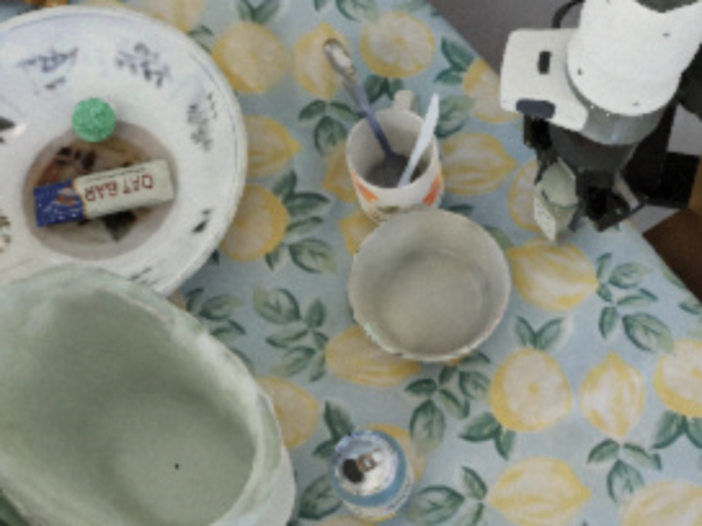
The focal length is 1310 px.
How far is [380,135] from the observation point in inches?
47.82

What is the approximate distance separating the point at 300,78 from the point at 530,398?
40.3cm

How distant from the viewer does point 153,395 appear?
1222 millimetres

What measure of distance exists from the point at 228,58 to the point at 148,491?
44.7 cm

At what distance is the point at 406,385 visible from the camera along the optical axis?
1.215m

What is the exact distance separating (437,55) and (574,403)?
1.264 ft

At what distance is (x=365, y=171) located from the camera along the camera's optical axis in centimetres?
127.8

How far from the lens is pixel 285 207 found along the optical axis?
1.293 metres

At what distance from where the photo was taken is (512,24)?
217.4 cm

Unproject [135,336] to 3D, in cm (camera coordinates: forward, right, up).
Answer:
(114.0, -18.1, -6.3)

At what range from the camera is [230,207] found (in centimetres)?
122.2

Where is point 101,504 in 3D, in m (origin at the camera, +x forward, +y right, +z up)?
(1.146, -0.211, -0.207)

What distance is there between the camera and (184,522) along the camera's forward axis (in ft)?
3.867

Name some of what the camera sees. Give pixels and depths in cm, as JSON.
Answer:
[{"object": "bin", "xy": [70, 465], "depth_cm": 116.1}, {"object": "large white patterned bowl", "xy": [117, 58], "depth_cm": 133.3}]
